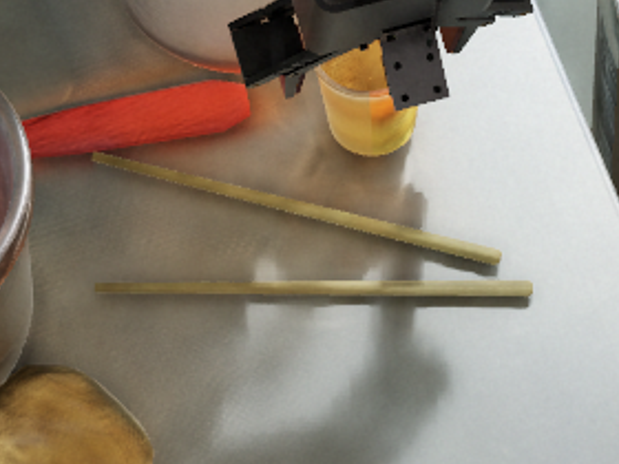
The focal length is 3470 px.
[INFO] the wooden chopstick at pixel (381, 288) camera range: 1.8 meters
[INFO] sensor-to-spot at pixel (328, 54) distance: 1.7 meters
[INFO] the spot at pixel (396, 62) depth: 1.6 meters
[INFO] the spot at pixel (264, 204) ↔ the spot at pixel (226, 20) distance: 0.1 meters
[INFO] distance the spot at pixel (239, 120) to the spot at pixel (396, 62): 0.2 meters
